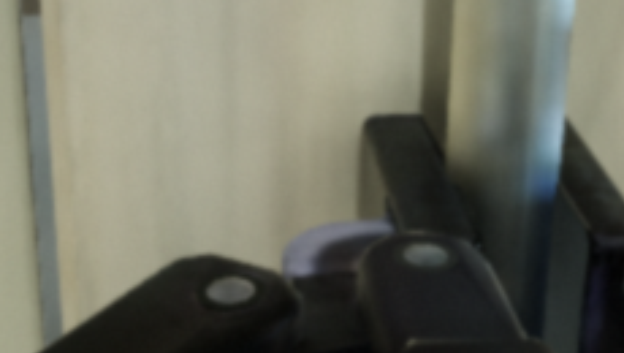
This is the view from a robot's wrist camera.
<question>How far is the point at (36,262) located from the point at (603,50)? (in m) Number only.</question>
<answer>0.092</answer>
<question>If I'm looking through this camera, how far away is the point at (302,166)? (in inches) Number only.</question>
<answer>6.7</answer>
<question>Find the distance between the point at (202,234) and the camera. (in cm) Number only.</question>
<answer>17.0</answer>
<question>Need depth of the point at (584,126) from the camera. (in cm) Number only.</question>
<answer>18.1</answer>
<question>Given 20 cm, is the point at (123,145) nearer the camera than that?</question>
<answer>yes</answer>
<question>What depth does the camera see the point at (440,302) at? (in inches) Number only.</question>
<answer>4.6</answer>
